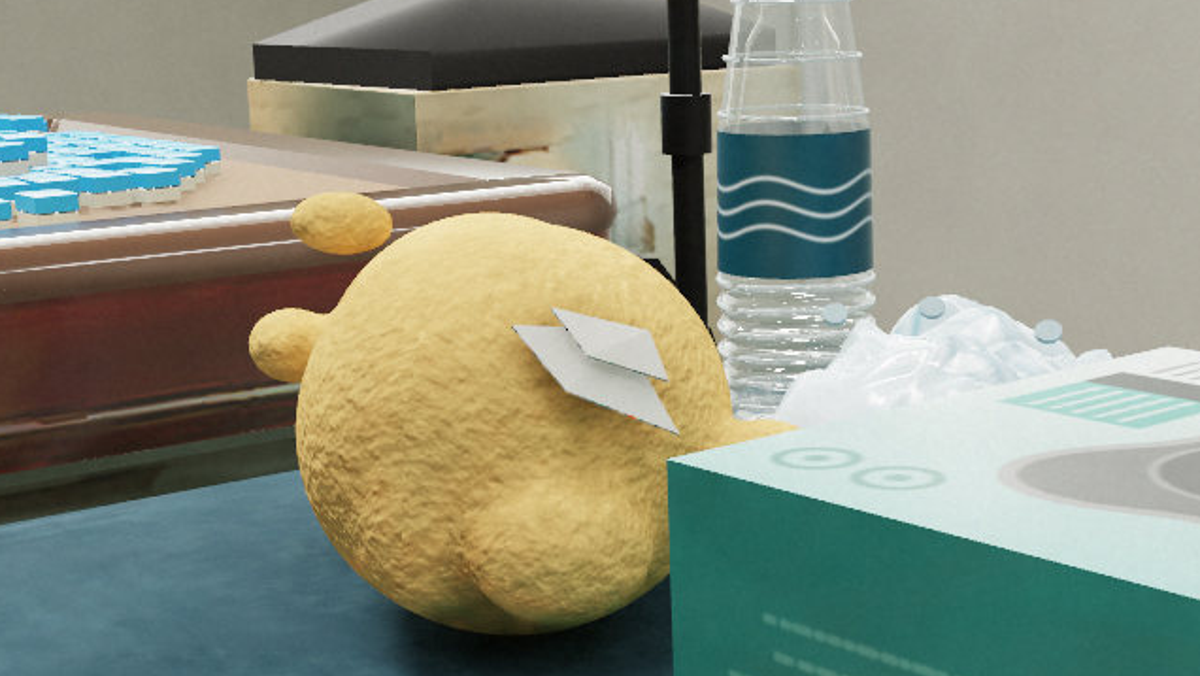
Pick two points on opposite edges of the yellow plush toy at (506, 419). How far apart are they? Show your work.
Real size: about 12.2 cm
Endpoints: (368, 262), (654, 587)
Apparent size = sqrt((654 - 368)^2 + (587 - 262)^2) = 433 px
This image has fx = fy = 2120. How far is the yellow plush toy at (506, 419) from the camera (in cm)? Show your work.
Distance from the camera = focal length * real size / apparent size = 2120 * 12.2 / 433 = 59.7 cm
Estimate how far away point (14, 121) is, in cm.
163.9
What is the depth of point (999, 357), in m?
0.66
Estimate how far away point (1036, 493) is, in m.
0.39
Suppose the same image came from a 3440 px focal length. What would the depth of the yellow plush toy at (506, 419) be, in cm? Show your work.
Distance from the camera = focal length * real size / apparent size = 3440 * 12.2 / 433 = 96.9 cm
